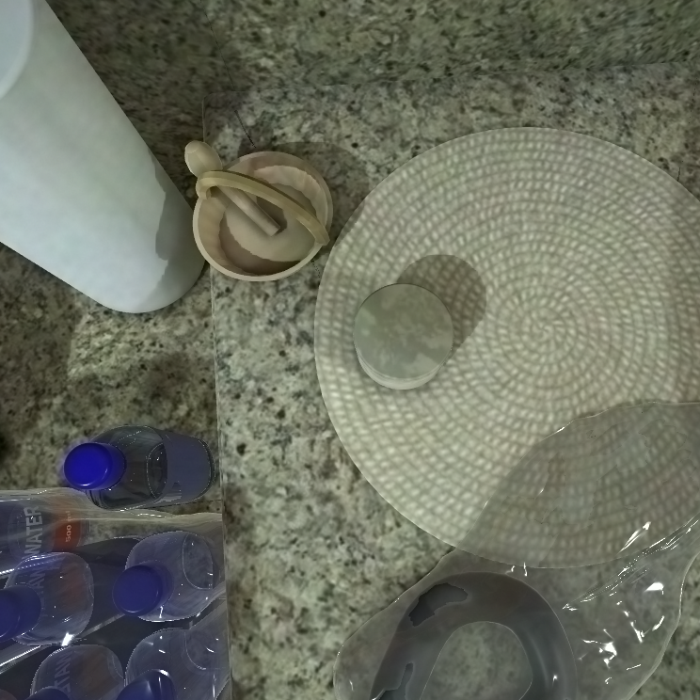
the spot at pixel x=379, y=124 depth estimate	47 cm
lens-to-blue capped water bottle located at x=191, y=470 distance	46 cm
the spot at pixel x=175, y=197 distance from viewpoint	50 cm
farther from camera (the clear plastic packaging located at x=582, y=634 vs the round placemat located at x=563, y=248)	the round placemat
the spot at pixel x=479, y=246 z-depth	44 cm
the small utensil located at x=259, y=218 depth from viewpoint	44 cm
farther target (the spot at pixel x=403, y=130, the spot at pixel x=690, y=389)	the spot at pixel x=403, y=130
